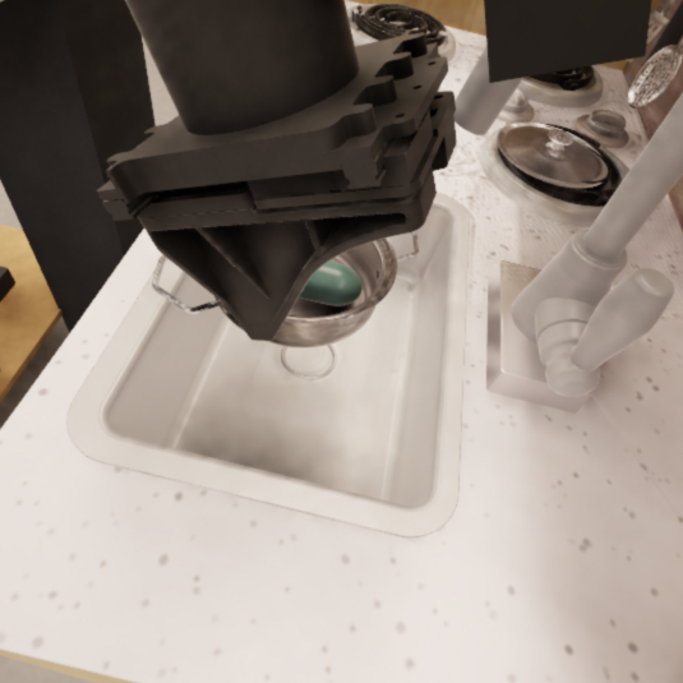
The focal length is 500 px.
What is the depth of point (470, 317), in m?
0.306
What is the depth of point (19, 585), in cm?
18.4
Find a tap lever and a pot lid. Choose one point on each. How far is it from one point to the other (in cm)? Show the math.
Tap lever: at (613, 315), depth ≈ 20.0 cm
Pot lid: at (527, 139), depth ≈ 40.9 cm
Gap in the image plane ≈ 16.4 cm
Depth gap = 40.9 - 20.0 = 20.9 cm
Total distance = sqrt(gap in the image plane^2 + depth gap^2) = sqrt(16.4^2 + 20.9^2) = 26.6 cm
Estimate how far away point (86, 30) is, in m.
0.485
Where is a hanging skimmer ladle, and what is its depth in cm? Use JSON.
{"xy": [650, 68], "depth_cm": 40.1}
